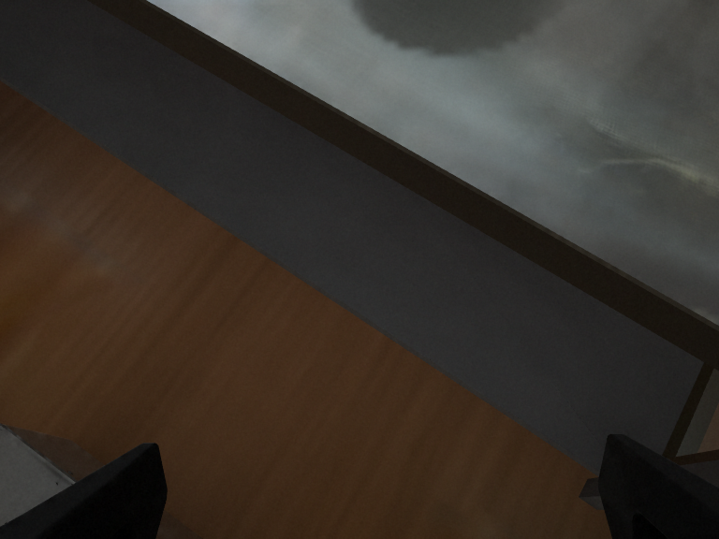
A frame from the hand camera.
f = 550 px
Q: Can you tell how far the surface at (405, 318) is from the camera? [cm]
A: approximately 90.7 centimeters
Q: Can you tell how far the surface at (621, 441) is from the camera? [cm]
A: approximately 10.0 centimeters
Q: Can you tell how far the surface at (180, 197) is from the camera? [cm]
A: approximately 103.2 centimeters
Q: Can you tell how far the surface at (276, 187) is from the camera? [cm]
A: approximately 101.6 centimeters
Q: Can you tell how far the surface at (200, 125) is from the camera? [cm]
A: approximately 107.7 centimeters
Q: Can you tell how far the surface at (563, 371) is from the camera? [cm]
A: approximately 86.2 centimeters
